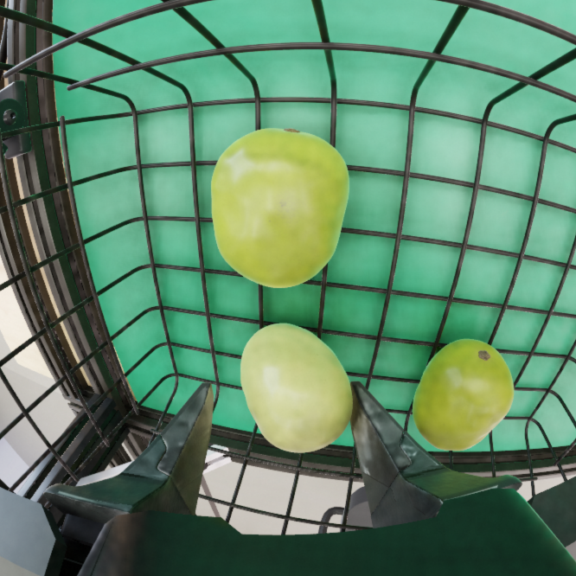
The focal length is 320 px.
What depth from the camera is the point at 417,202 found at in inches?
4.58

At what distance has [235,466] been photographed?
1.656 m

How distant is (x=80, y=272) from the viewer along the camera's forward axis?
0.552 ft

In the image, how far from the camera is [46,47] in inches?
4.08

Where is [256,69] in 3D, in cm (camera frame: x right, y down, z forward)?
(-1.1, -8.3, 10.3)

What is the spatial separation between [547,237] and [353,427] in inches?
4.61

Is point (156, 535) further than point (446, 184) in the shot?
No

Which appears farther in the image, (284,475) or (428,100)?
(284,475)

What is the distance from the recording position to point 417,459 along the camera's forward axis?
0.281 feet

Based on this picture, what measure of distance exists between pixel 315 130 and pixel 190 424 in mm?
115

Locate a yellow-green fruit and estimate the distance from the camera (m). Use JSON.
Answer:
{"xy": [455, 399], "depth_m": 0.109}

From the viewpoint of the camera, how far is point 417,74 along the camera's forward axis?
3.67 inches

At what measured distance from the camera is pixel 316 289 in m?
0.144

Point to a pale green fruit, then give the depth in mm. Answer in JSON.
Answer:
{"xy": [282, 364], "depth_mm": 114}

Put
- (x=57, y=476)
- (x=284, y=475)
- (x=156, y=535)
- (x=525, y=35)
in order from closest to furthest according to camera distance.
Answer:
(x=156, y=535) → (x=525, y=35) → (x=57, y=476) → (x=284, y=475)

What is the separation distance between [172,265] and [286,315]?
6.1 cm

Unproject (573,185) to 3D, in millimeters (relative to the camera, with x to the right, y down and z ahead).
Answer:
(121, -43, 94)

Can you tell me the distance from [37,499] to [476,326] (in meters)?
0.261

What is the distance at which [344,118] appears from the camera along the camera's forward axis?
107 mm
